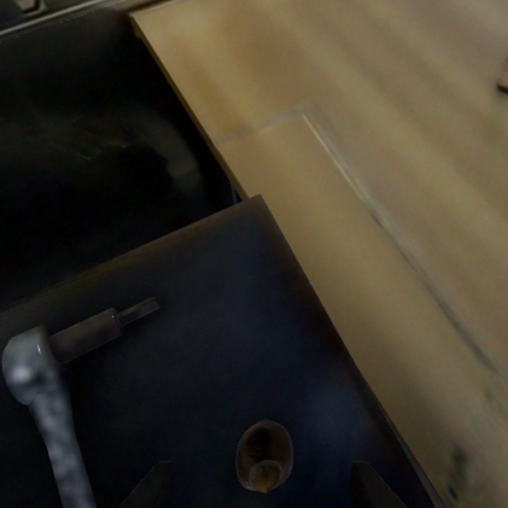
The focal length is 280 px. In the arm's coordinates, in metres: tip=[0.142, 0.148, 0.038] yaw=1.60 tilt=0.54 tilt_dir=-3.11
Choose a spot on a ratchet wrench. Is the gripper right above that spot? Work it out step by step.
Ratchet wrench: at (27, 371)
Spot straight below the gripper: (263, 443)
Gap right in the image ≈ -0.080 m
Gap up in the image ≈ 0.026 m
Image right, in the arm's axes = (cos(yaw), sin(yaw)) = (cos(1.60), sin(1.60)) = (-0.029, 1.000)
Image up, in the arm's axes = (-sin(yaw), cos(yaw)) = (-1.000, -0.029)
Move = gap right · image right + gap up · image up = -0.080 · (-0.029, 1.000) + 0.026 · (-1.000, -0.029) = (-0.024, -0.081) m
Target = tip + move = (0.142, 0.148) + (-0.024, -0.081) = (0.118, 0.067) m
Distance to move = √((-0.024)² + (-0.081)²) = 0.084 m
Lined up (within 0.02 m)? 0.084 ≥ 0.02, so no
